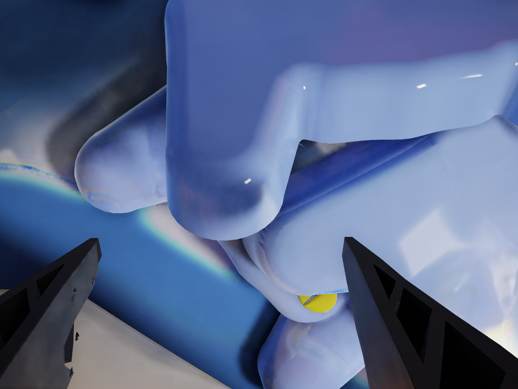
Query: Could you work out how far sideways the hand must move to line up with the point at (475,300)? [m] Round it.
Result: Roughly 0.07 m to the right for the point at (475,300).
Query: How far away from the viewer does the point at (475,300) sit? [m] Round it.
Result: Roughly 0.15 m.
